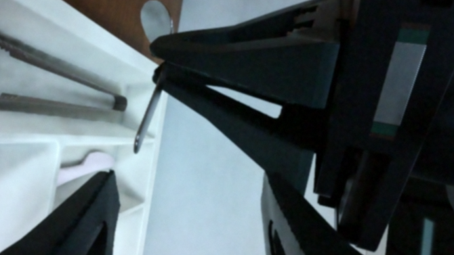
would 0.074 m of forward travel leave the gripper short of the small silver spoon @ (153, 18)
yes
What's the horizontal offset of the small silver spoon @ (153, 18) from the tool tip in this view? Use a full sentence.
The lateral shift required before the jaws line up with the small silver spoon @ (153, 18) is 0.024 m left.
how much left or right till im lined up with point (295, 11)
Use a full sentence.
The sideways correction needed to align the end effector with point (295, 11) is 0.043 m right.
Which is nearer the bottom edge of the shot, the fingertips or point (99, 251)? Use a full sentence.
Point (99, 251) is nearer the bottom of the shot than the fingertips.
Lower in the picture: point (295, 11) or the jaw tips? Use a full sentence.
The jaw tips are lower in the picture.
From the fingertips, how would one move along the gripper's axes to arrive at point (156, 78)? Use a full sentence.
Measured from the fingertips in the gripper frame, point (156, 78) lies 0.016 m left, 0.005 m up and 0.061 m forward.
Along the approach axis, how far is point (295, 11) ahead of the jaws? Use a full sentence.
Along where the gripper points, the separation between its tips and point (295, 11) is 0.068 m.
